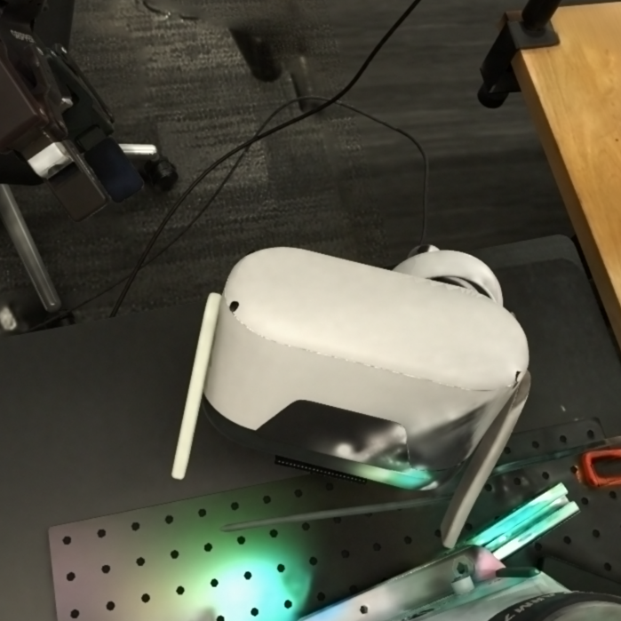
How far is the headset located at (351, 402) from the spot at pixel (444, 100)? A rough figure will do. -> ~140 cm
How far is the spot at pixel (340, 585) from the spot at pixel (588, 72)? A rough figure will do. -> ~59 cm
How far is the spot at pixel (593, 359) from the spot at pixel (148, 31)? A rough figure will do. -> ~130 cm
How far is the spot at pixel (37, 120) from the spot at pixel (42, 441)? A rough figure will do. -> ~33 cm
I want to know how far the headset located at (351, 402) is from the camera. A rough figure will do. -> ~45 cm
Guess how far the spot at pixel (340, 585) is from the lens. A rough figure will do. -> ~60 cm
Give me the range from the camera to the spot at pixel (37, 120). A rough figure will do. -> ~35 cm
How far into the scene is the spot at pixel (588, 72), counting from the camera? A rough figure will do. -> ~85 cm
